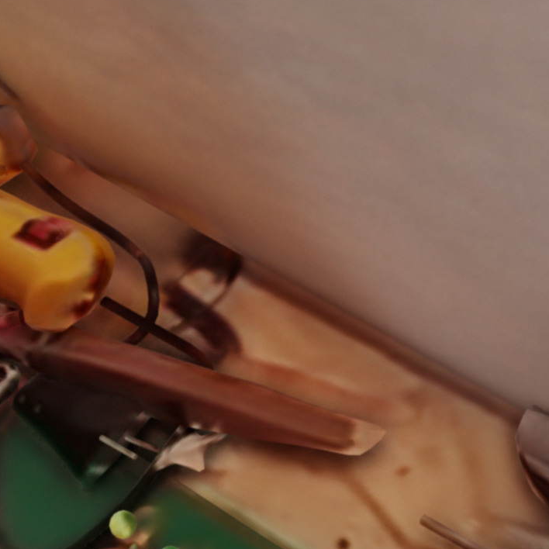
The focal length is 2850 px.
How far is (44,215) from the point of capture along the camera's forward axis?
0.958 metres

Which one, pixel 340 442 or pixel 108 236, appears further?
pixel 108 236

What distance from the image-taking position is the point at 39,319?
936mm

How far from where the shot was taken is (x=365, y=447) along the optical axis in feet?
2.927

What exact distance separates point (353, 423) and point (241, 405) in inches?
1.50

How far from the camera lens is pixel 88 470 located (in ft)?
3.000

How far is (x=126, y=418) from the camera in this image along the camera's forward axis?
920 mm

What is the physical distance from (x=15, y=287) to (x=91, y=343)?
3.2 cm

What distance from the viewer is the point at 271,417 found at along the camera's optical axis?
0.903 metres

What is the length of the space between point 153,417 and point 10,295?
67 millimetres

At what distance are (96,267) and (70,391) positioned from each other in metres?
0.041

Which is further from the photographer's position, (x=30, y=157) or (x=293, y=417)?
(x=30, y=157)

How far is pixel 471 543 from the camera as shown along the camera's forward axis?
85.8 centimetres

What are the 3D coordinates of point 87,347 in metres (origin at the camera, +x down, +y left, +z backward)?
(0.024, 0.062, -0.938)

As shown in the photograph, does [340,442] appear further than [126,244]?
No

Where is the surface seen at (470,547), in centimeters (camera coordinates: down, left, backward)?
(8.2, -5.9, -85.7)

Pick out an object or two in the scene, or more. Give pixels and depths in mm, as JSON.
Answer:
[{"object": "brown stick", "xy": [215, 397], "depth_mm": 913}]

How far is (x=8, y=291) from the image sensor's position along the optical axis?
946 mm
